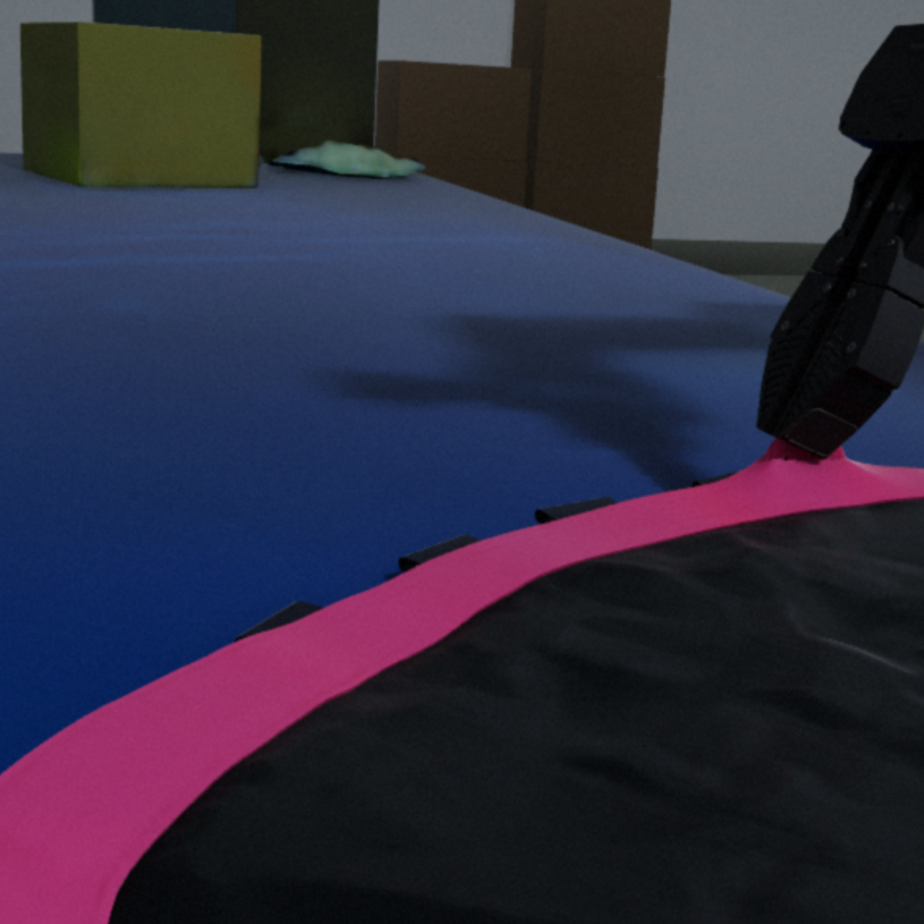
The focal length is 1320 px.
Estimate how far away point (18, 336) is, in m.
0.903
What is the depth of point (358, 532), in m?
0.554
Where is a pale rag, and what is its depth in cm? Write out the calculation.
Pixel: (367, 155)
Endpoints: (288, 152), (425, 168)
Span in pixels = √((425 - 288)² + (168 - 152)²) = 138 px
Actual span ≈ 26.1 cm
Depth = focal length × actual span / span in pixels = 1320 × 26.1 / 138 = 249.7 cm
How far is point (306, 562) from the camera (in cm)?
51.6
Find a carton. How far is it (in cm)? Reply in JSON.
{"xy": [84, 136], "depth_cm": 197.6}
